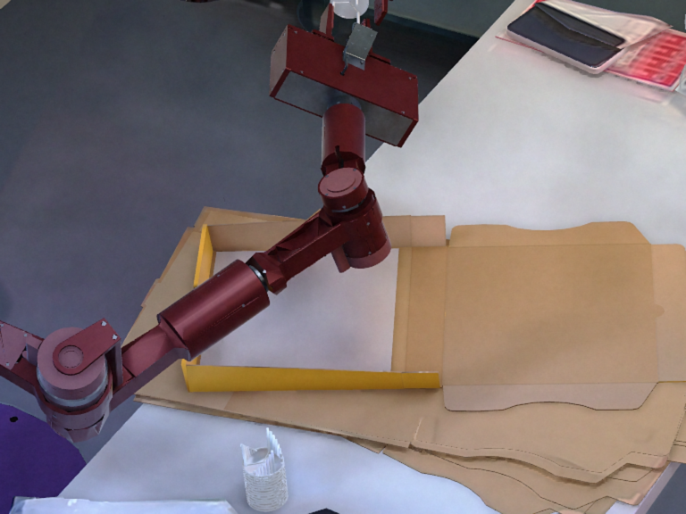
In this photo, does the flat brown cardboard boxes near (x=577, y=431) lie less than 2 m from the point the shot was taken from? Reply YES or NO.

NO

What distance separates the cardboard pizza box near (x=565, y=344) from the camera? Round it.

2.9 m

Give me the depth of pixel (x=405, y=435). Round it.

2.8 m

How far off is pixel (x=622, y=43) from whoever took this picture? Round it.

3.3 m

What is the Euclidean distance between pixel (x=381, y=280) and the flat brown cardboard boxes near (x=577, y=431)? Round it.

0.3 m

Tell me how far into the scene pixel (x=242, y=400) sits, measured from the camera. Round it.

2.9 m

